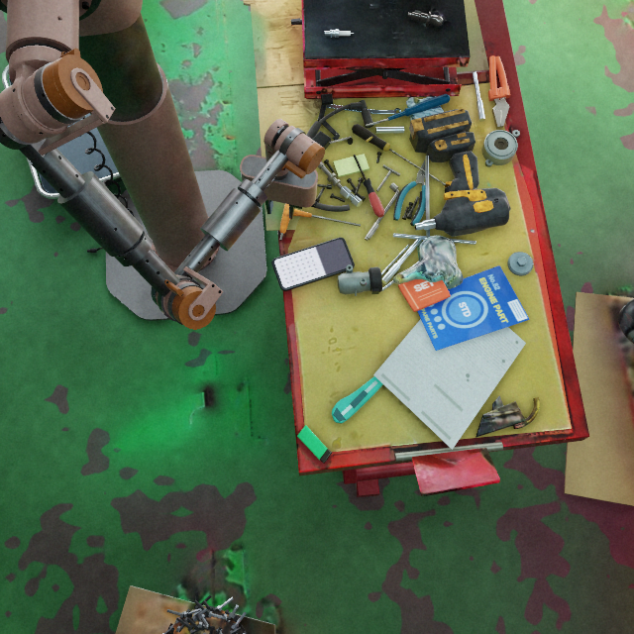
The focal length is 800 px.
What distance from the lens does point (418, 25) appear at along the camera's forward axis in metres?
1.721

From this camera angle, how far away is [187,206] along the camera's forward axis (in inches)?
81.40

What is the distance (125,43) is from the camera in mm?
1450

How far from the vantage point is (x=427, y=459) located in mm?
1561

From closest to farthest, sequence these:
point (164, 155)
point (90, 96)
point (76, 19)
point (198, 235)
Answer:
point (90, 96) < point (76, 19) < point (164, 155) < point (198, 235)

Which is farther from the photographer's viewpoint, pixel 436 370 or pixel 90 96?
pixel 436 370

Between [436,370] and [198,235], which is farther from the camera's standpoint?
[198,235]

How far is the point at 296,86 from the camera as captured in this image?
1.852 m

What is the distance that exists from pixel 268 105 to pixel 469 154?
470 mm

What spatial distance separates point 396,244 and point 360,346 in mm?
244

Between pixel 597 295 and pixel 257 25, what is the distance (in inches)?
49.39

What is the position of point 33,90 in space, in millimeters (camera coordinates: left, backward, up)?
(358, -1009, 285)

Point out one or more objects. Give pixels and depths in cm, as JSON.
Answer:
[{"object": "light grey rectangular sheet", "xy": [413, 379], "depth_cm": 161.0}, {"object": "blue rectangular packet", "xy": [466, 314], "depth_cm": 166.3}, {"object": "cordless drill", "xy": [466, 202], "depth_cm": 169.4}, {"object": "black smartphone", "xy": [300, 266], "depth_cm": 169.9}, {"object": "red handled screwdriver", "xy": [372, 195], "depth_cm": 173.4}]

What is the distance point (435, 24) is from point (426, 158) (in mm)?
279

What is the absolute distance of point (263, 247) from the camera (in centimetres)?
241.9

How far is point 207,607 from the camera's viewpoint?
2.059 m

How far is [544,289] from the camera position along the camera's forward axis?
5.548ft

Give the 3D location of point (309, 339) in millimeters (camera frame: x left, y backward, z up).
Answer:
(15, -1657, -46)
